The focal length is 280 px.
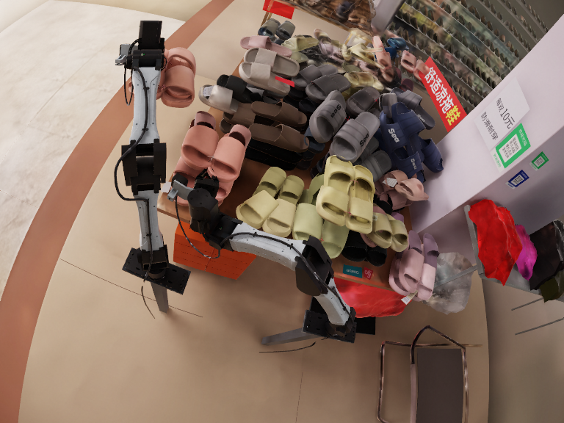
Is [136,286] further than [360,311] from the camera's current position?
Yes

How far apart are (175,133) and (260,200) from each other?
4.677ft

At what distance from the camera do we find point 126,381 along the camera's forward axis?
3.770 ft

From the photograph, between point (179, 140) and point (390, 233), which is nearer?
point (390, 233)

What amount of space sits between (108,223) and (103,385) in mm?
964

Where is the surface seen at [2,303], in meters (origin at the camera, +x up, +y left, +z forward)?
(-0.538, 1.630, 0.995)

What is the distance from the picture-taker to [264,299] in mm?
1683

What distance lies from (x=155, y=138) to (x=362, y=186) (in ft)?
2.37

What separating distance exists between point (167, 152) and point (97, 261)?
0.93 metres

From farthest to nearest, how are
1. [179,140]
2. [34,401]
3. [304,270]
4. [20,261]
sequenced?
[179,140] → [20,261] → [34,401] → [304,270]

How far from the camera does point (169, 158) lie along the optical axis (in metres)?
1.90

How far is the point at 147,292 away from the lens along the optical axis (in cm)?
143.3

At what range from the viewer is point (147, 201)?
0.58 metres

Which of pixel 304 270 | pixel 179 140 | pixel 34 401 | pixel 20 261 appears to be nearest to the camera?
pixel 304 270

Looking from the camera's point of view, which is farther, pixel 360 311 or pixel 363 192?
pixel 360 311

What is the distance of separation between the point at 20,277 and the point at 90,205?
0.67m

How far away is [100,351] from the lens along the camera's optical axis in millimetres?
1166

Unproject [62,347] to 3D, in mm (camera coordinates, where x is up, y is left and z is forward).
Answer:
(-742, 1194, 1077)

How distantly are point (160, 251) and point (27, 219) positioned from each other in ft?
4.70

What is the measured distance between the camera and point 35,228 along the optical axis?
4.217ft

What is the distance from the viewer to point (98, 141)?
67.98 inches

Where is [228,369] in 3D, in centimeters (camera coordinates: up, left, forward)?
(-88.8, 30.4, 139.7)

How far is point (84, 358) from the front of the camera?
110.8 centimetres
